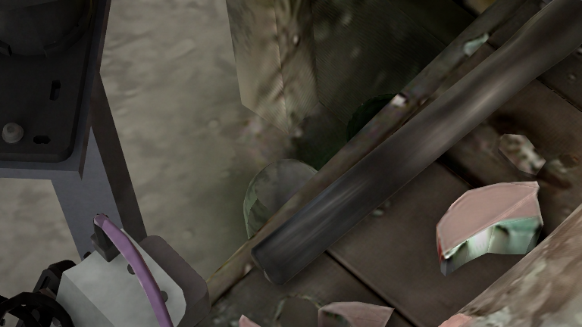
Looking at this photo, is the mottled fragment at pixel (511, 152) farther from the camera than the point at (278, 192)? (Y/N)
N.
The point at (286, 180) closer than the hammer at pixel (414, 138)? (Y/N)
N.
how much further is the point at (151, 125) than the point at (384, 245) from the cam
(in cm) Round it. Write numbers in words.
Ninety-three centimetres.
